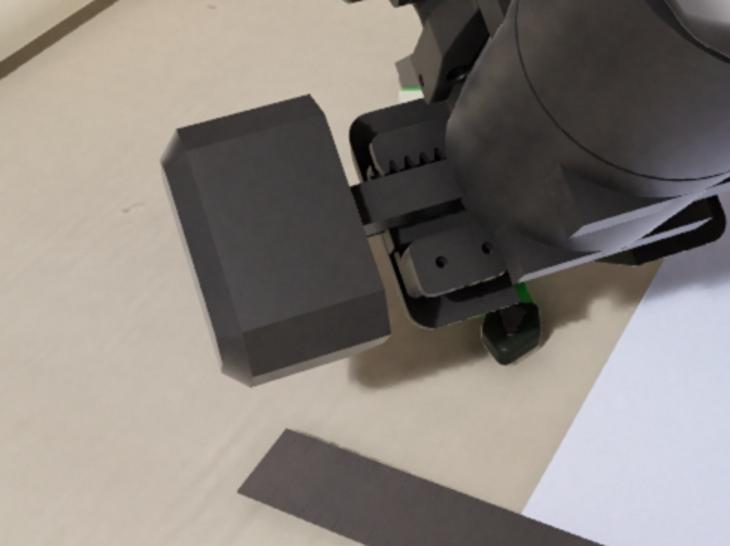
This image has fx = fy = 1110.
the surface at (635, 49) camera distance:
17 cm
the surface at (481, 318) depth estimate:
36 cm
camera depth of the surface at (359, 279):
25 cm
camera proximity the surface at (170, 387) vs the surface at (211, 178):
The surface at (211, 178)
